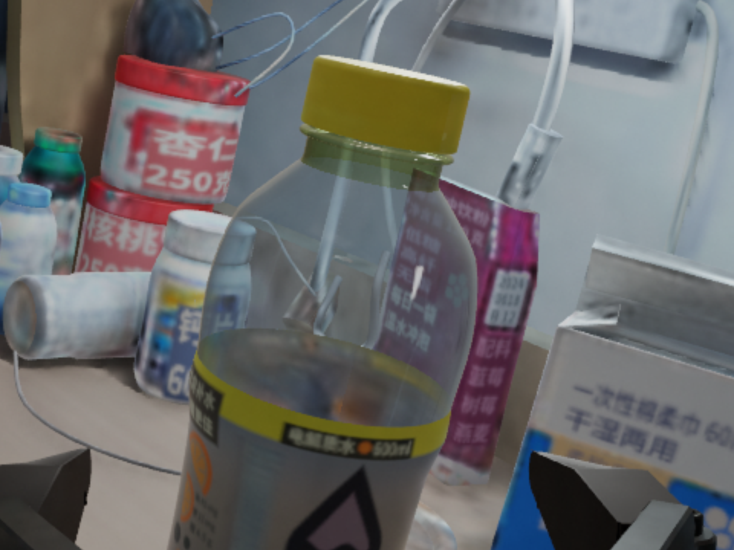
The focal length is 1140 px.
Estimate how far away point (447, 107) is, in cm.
27.1
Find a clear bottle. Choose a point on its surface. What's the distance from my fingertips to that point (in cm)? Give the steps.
Where the fingertips would meet: pixel (305, 455), depth ≈ 23.2 cm
Clear bottle: pixel (318, 268), depth ≈ 26.6 cm
Ahead = object depth - fingertip depth = 26.6 - 23.2 = 3.4 cm
Right of the fingertips ≈ 0.5 cm
Down from the fingertips ≈ -3.9 cm
Total distance = √(ahead² + right² + down²) = √(3.4² + 0.5² + (-3.9)²) = 5.2 cm
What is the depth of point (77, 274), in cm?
71.9
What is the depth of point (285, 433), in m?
0.273
